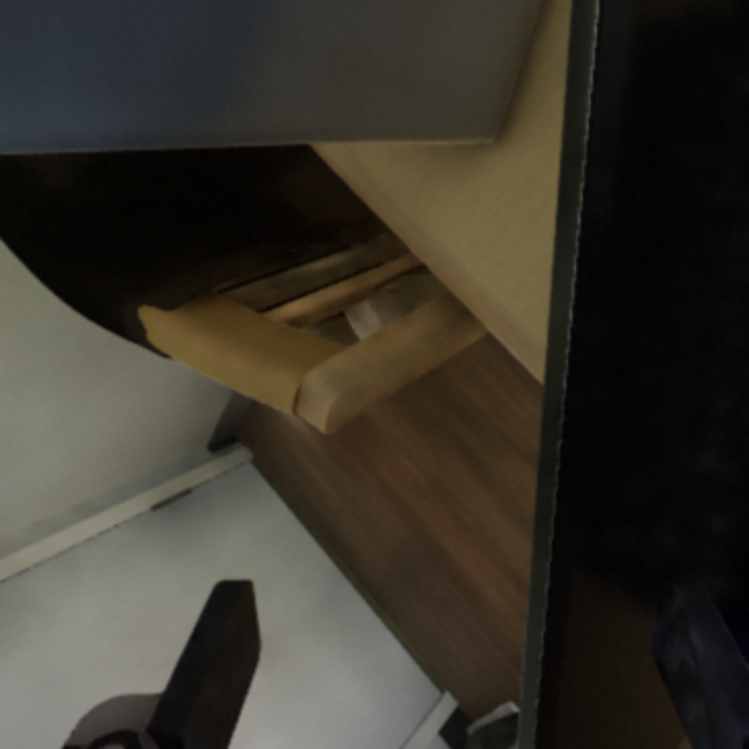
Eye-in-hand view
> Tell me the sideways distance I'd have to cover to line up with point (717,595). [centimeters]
12.4 right
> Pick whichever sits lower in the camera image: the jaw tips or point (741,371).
the jaw tips
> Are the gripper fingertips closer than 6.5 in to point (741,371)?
yes
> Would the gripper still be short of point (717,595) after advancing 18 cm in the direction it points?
no
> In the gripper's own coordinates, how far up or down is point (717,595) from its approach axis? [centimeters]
8.8 down
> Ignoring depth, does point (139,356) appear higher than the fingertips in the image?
yes
